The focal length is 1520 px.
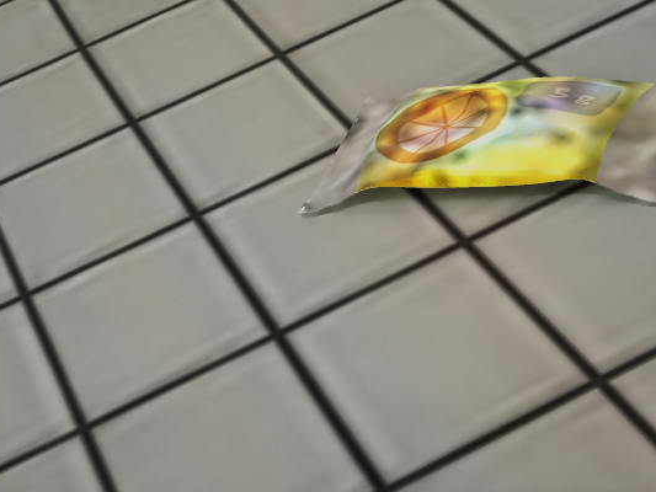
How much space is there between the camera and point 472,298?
0.266m

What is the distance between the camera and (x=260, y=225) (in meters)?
0.301

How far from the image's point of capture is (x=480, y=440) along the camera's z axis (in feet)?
0.779

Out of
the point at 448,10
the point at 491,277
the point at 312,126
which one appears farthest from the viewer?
the point at 448,10

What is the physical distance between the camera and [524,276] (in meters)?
0.266

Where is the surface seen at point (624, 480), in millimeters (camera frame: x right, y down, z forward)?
(43, 34, 223)

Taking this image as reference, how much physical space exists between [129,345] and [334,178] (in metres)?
0.055

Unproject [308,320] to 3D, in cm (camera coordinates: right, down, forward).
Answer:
(-0.4, 1.3, 27.3)

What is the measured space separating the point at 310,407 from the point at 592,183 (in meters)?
0.070

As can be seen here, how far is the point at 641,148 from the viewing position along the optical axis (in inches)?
11.17

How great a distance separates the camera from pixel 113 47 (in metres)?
0.382

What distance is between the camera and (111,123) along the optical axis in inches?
13.82

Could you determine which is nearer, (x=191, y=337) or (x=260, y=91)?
(x=191, y=337)

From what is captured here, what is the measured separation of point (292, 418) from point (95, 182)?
0.100 meters

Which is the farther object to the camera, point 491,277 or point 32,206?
point 32,206

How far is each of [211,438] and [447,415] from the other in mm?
41

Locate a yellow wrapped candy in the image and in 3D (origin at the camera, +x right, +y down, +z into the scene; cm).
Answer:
[410,143], at (1.6, -2.0, 29.8)

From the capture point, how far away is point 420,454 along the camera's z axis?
239 mm
